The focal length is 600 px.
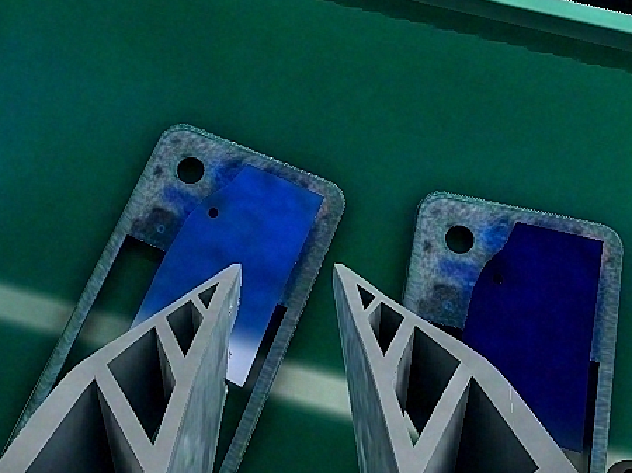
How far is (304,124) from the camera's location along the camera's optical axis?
0.237 m

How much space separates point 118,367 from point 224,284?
1.02 inches

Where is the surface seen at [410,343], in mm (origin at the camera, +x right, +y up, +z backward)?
(14, -15, -88)

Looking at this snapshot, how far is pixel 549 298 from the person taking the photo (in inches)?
8.73

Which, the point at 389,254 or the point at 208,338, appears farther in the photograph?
the point at 389,254

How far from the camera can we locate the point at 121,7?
0.242m

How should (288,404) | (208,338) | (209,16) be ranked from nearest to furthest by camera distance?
(208,338)
(288,404)
(209,16)

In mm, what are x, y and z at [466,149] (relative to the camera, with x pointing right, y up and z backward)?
(60, 35, -237)

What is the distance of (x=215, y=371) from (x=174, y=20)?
0.193 meters

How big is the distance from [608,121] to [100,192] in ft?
0.668

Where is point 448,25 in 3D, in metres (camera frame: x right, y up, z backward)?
(0.055, 0.088, -0.244)

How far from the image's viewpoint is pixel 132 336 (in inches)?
3.33

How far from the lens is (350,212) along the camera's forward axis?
0.761 ft

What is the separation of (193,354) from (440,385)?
34 mm

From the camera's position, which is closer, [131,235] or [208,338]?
[208,338]

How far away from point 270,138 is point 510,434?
18.1cm

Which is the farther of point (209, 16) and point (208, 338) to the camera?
point (209, 16)

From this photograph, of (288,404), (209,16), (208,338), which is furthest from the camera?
(209,16)

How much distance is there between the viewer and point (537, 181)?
23.5 centimetres

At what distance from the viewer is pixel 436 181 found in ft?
0.769

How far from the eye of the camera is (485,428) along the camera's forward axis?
0.076 m

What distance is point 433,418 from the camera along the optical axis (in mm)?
71

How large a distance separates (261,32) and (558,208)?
13.8 centimetres
